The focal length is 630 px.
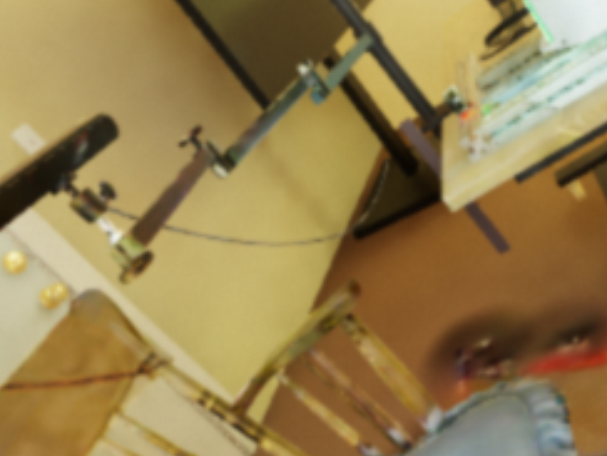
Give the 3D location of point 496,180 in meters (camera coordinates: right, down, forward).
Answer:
(0.262, -0.064, 0.830)

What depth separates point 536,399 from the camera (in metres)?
0.862

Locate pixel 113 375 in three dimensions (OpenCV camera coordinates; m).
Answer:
(-0.270, 0.209, 0.984)

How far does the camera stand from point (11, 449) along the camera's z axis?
2.778 ft

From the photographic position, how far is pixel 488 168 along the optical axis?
82.8cm

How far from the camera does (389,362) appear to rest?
928 millimetres

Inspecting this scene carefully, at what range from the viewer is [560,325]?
1.617m

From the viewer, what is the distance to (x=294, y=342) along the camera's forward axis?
0.960m

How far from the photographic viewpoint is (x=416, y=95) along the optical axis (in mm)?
1134

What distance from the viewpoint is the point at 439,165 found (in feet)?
3.271

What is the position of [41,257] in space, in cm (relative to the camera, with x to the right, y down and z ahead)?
(-74.7, 7.7, 195.0)

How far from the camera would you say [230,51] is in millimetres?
2084
